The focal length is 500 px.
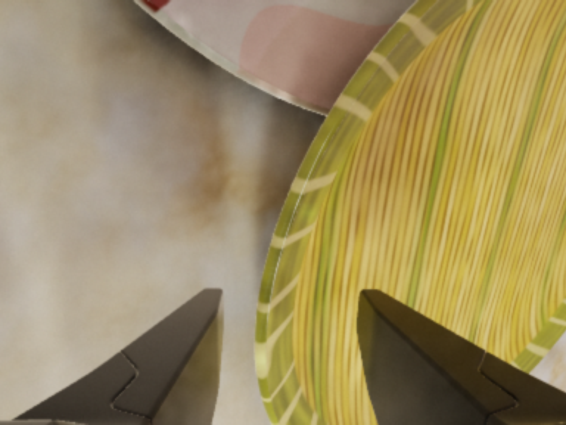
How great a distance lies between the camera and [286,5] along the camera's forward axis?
0.359ft

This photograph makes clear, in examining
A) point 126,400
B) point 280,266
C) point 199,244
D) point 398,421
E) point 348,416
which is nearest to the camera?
point 126,400

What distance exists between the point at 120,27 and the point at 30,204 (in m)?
0.04

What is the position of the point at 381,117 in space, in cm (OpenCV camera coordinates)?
(2.2, -2.1, 11.2)

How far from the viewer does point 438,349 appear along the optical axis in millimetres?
77

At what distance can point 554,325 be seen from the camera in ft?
0.69

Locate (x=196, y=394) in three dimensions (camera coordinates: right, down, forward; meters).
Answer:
(-0.014, 0.029, 0.079)

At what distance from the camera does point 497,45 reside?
12.7cm

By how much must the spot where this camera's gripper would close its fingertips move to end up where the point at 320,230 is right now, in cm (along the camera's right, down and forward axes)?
(0.7, -1.8, 0.6)

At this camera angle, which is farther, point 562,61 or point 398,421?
point 562,61

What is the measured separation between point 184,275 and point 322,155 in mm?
52

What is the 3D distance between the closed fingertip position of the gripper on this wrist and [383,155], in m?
0.04

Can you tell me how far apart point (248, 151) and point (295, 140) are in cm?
1.4

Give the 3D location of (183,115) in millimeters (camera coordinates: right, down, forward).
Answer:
(-23, -22, 115)

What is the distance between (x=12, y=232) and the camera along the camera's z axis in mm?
104

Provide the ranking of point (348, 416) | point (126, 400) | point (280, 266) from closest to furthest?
point (126, 400) → point (280, 266) → point (348, 416)

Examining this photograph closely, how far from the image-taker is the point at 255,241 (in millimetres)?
136

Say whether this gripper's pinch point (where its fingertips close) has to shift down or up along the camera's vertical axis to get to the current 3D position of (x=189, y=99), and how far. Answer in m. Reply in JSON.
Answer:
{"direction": "up", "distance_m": 0.048}

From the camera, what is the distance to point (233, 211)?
0.13 metres

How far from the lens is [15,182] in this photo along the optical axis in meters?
0.10

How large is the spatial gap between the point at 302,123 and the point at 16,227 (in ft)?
0.24

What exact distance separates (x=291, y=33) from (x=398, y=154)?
0.130 ft

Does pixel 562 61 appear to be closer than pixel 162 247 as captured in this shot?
No

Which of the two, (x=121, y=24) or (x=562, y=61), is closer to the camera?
(x=121, y=24)

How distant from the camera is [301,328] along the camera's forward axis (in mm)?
127

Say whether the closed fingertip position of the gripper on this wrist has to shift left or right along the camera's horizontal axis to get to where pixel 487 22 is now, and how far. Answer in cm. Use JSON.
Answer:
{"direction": "right", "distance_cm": 4.7}
